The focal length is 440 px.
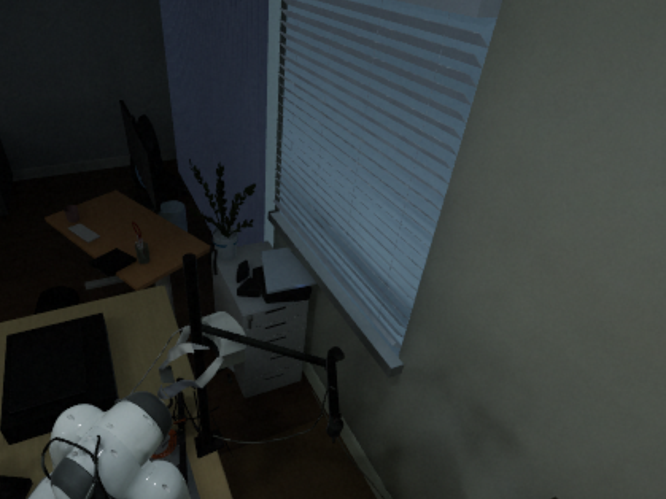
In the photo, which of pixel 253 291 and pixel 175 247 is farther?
pixel 175 247

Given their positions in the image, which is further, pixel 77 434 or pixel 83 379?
pixel 83 379

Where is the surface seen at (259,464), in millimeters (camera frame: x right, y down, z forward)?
(-378, 1103, 2196)

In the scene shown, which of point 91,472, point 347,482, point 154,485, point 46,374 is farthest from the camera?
point 347,482

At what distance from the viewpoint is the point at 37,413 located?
1.319 meters

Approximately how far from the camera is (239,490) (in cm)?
207.6

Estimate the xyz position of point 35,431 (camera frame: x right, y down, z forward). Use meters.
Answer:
(-0.980, 0.603, 1.329)

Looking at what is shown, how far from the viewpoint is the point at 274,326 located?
2.260m

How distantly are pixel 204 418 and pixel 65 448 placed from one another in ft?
2.136

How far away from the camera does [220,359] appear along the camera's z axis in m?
1.085

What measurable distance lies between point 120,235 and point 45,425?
4.317 ft

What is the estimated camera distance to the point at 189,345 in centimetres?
111.4

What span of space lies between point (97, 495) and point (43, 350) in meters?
1.130

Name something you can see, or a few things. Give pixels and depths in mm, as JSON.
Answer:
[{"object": "black rectangular slab", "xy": [32, 367], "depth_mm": 1437}, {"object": "plant", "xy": [228, 232], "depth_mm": 2387}]

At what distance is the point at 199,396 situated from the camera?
126.0cm

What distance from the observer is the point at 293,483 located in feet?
7.034

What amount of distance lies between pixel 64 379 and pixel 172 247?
1089mm

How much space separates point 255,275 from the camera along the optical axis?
7.472 ft
